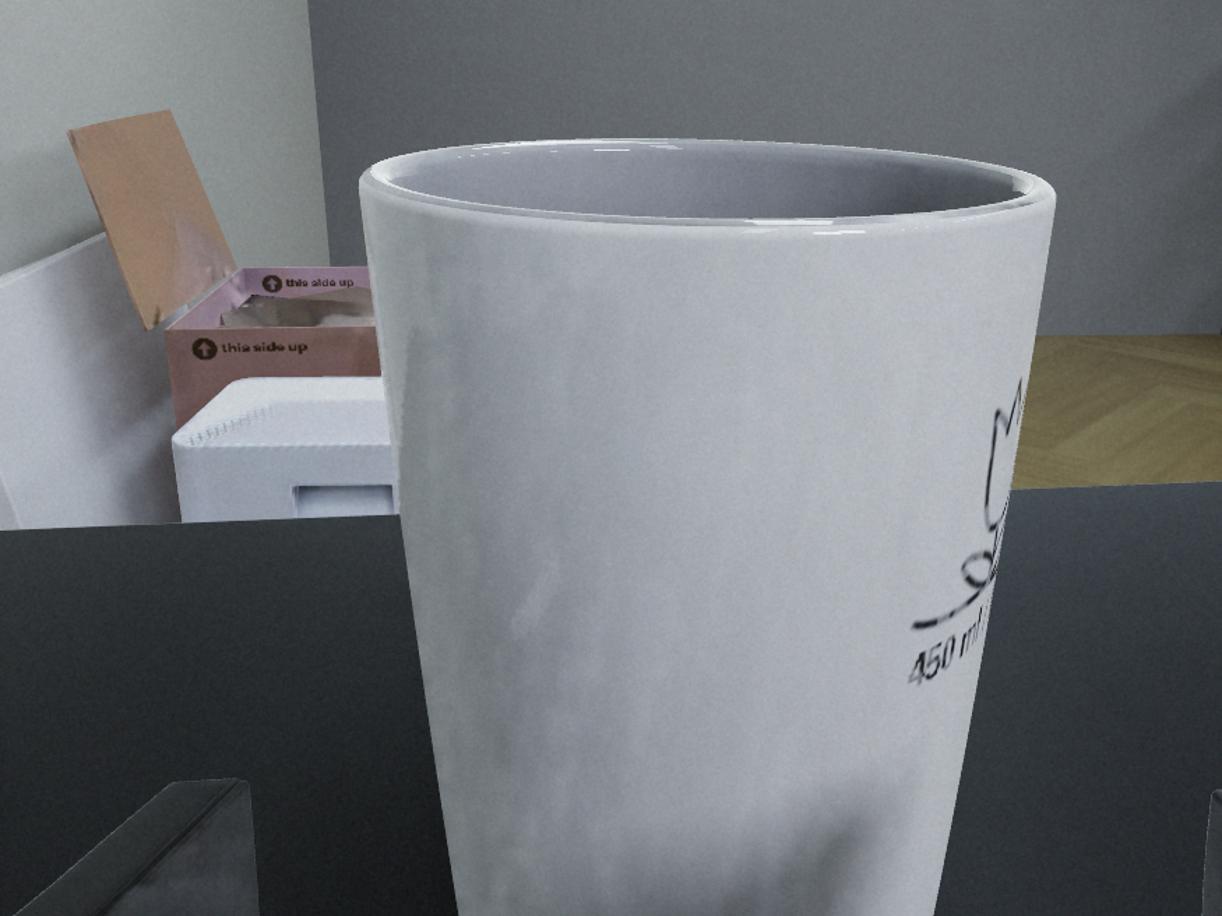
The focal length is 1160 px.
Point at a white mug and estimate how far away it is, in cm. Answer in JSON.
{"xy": [707, 462], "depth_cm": 11.4}
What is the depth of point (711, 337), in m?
0.109
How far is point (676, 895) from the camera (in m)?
0.134
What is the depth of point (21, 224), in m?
1.557
